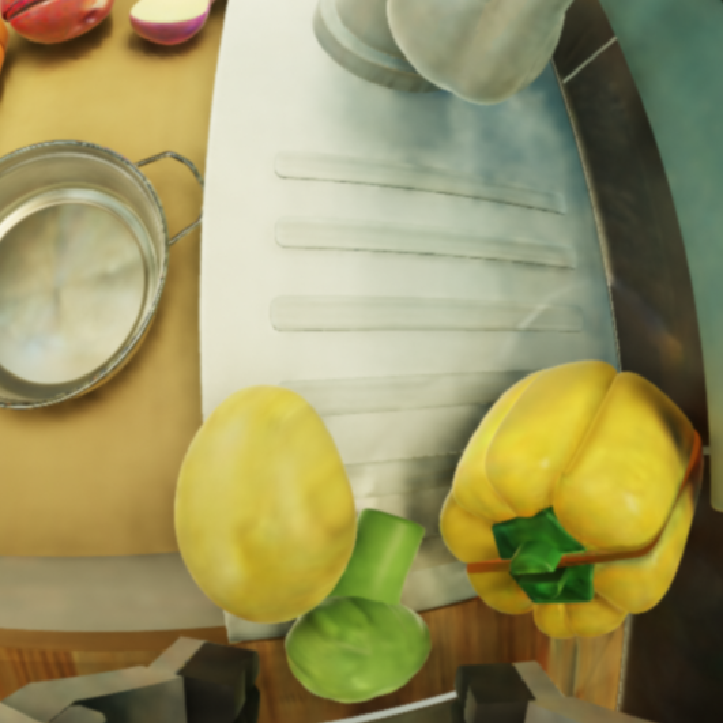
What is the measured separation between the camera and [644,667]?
0.104 meters

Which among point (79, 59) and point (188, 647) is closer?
point (188, 647)

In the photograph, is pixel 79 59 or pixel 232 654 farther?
pixel 79 59

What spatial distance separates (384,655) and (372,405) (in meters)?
0.051

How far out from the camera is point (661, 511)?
0.185 feet

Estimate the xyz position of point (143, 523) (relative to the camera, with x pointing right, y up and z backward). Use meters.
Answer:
(-0.082, -0.059, -0.155)

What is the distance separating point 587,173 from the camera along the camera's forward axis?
0.133m

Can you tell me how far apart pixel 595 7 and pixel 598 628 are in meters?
0.179

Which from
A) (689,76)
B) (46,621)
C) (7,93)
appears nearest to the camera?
(689,76)

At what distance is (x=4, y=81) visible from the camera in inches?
6.18

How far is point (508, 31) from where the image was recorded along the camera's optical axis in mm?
63

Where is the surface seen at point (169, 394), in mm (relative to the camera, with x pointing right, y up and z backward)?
(-72, -12, -166)

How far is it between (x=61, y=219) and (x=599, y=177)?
7.86 inches

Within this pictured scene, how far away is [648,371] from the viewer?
0.375ft

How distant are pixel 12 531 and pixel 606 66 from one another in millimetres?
266

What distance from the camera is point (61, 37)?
0.154 metres

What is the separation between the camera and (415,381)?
104mm
